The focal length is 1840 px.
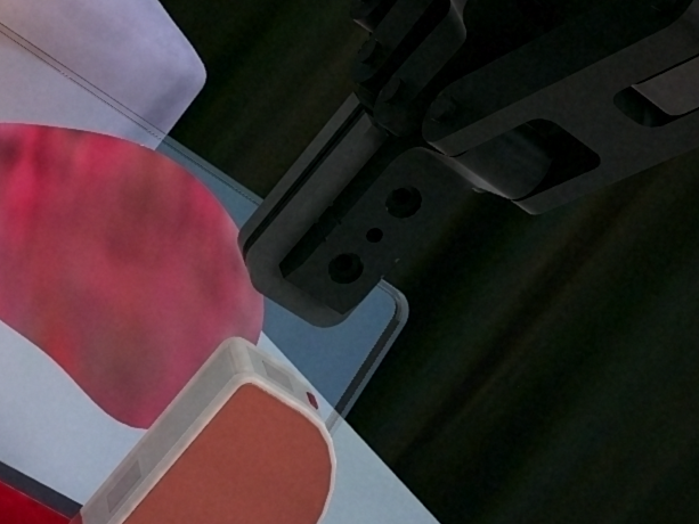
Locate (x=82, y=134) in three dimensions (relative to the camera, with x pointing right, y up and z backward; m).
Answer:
(-0.056, 0.027, -0.385)

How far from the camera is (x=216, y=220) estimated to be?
1.318 ft

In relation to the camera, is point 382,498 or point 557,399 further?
point 557,399

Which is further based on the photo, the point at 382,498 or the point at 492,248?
the point at 492,248

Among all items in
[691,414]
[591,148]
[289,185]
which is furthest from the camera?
[691,414]

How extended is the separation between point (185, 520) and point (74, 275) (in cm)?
8.1

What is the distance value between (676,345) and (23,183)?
33.9 centimetres

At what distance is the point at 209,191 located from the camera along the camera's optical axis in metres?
0.400

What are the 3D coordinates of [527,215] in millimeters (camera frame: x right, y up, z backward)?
(67, 17, -691)

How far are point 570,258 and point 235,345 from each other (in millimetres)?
369

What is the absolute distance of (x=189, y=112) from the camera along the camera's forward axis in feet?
2.474

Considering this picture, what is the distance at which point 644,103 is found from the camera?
0.283 m

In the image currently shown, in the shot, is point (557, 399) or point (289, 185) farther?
point (557, 399)

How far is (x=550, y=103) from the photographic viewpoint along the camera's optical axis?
28.1 centimetres

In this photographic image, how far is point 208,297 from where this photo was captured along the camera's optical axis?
40.5 centimetres

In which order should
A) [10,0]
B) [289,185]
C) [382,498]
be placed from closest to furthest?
[289,185] < [10,0] < [382,498]

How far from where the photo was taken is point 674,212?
2.186 feet

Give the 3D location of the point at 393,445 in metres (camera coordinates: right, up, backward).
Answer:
(0.017, -0.071, -0.707)

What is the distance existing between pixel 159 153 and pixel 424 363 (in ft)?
1.059

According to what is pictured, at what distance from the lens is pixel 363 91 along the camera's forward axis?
337mm

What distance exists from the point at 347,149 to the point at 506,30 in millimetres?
36

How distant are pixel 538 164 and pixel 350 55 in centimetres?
43.1

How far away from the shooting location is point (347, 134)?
0.324 metres
